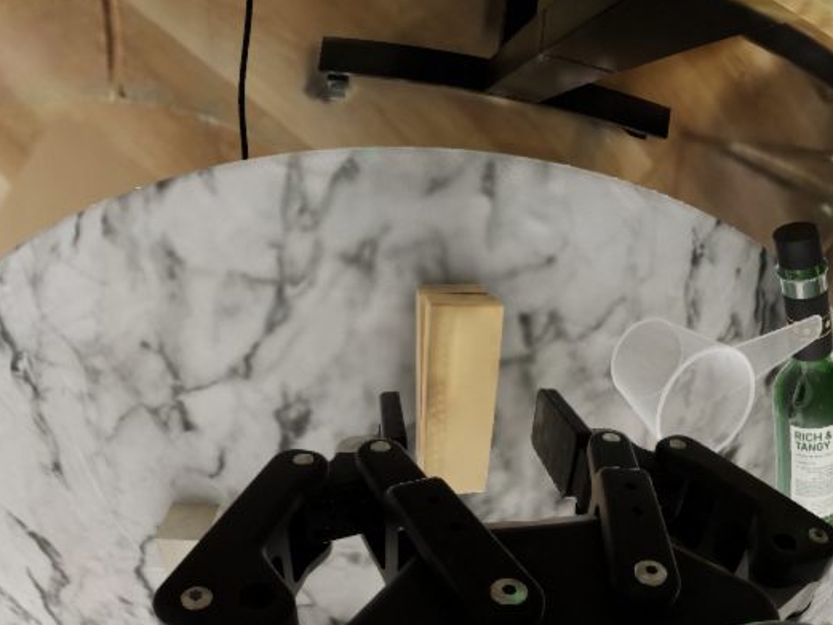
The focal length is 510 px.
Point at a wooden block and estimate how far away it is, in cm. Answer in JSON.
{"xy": [464, 403], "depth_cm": 17.7}
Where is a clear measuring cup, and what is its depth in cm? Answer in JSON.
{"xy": [705, 386], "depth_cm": 18.6}
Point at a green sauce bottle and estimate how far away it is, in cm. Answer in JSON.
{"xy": [805, 390], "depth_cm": 18.0}
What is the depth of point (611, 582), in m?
0.073
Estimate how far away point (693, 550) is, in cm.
10.8
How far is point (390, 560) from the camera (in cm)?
10.3
